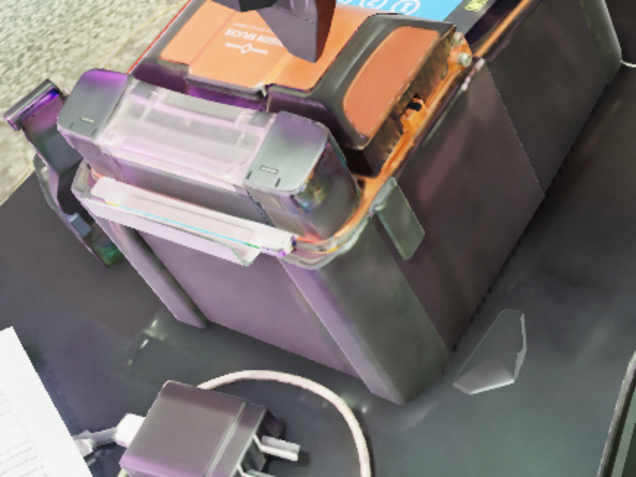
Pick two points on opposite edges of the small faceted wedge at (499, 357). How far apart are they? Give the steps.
True span ≈ 3.5 cm
Endpoints: (475, 393), (524, 321)
Apparent span = √((524 - 475)² + (393 - 321)²) = 87 px
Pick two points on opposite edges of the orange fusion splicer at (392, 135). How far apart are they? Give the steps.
True span ≈ 16.8 cm
Endpoints: (178, 10), (531, 216)
Apparent span = √((531 - 178)² + (216 - 10)²) = 409 px
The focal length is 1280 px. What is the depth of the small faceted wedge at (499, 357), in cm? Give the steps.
Distance from the camera = focal length · true span / apparent span = 1280 · 3.5 / 87 = 51.5 cm
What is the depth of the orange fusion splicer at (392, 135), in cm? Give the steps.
Distance from the camera = focal length · true span / apparent span = 1280 · 16.8 / 409 = 52.6 cm
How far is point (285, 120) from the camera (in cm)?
44.6
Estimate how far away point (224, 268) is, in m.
0.497
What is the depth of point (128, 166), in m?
0.485
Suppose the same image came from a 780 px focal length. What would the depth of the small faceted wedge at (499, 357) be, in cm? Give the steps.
Distance from the camera = focal length · true span / apparent span = 780 · 3.5 / 87 = 31.4 cm
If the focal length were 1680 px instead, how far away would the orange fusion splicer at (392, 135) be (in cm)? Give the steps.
Distance from the camera = focal length · true span / apparent span = 1680 · 16.8 / 409 = 69.0 cm
